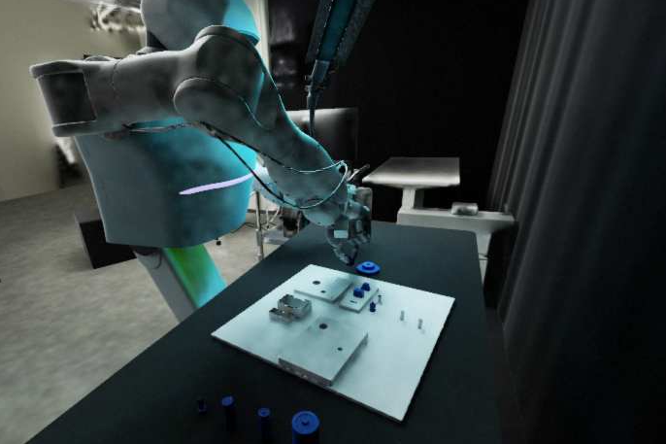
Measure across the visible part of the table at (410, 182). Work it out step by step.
Actual size ≈ 59.9 cm
Edge pixels: (362, 182), (460, 182)
Apparent size = 460 - 362 = 98 px
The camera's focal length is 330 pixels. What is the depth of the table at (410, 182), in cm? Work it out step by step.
Distance from the camera = focal length * actual size / apparent size = 330 * 59.9 / 98 = 201.7 cm
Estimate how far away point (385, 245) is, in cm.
107.1
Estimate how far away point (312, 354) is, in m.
0.571
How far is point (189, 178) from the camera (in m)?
0.655
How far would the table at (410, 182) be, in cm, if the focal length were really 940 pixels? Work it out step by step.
Distance from the camera = focal length * actual size / apparent size = 940 * 59.9 / 98 = 574.6 cm
